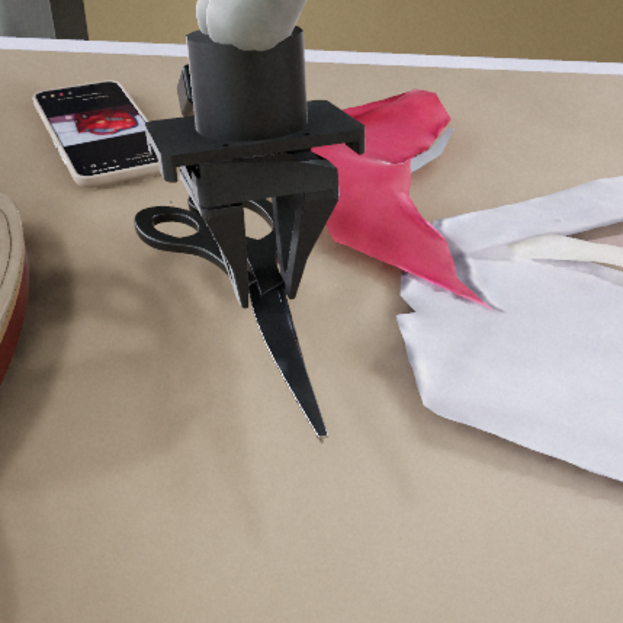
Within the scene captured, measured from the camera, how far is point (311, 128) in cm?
38.3

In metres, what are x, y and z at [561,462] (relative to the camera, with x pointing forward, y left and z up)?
(0.410, -0.132, -0.080)

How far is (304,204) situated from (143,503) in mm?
167

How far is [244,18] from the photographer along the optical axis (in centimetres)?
33.8

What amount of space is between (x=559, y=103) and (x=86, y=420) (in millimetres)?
554

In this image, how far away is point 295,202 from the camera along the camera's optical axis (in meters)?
0.399

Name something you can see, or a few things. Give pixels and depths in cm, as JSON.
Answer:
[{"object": "white sheet", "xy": [548, 336], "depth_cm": 47.8}, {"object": "phone", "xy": [115, 143], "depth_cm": 62.5}]

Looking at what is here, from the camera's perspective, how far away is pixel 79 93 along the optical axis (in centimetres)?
69.0

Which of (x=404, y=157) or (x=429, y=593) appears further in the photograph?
(x=404, y=157)

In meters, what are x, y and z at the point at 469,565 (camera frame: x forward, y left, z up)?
(0.361, -0.074, -0.118)

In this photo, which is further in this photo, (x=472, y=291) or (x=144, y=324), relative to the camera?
(x=472, y=291)

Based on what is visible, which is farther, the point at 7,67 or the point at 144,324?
the point at 7,67

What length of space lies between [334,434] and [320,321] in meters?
0.092

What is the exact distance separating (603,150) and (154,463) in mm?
491

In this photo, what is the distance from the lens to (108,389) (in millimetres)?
434

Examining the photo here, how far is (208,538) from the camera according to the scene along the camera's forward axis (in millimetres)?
365

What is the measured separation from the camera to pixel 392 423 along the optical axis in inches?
16.73

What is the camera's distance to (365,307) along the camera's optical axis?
1.638ft
